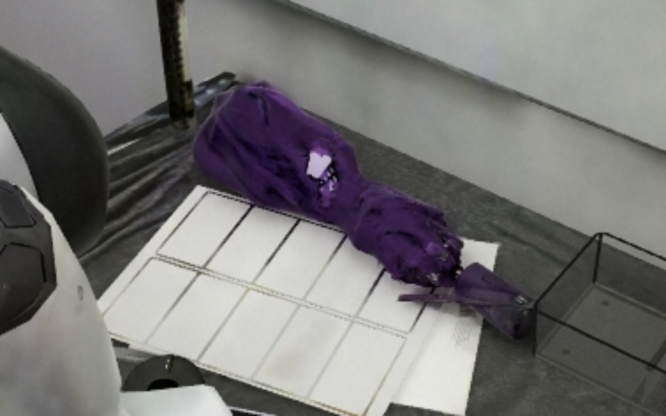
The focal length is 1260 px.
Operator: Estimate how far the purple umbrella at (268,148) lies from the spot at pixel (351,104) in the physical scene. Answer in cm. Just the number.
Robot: 16.1
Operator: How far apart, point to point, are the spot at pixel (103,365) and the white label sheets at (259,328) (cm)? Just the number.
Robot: 65.1
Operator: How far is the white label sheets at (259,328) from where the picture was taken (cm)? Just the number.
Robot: 110.1
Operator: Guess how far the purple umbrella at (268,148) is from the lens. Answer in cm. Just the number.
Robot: 119.3
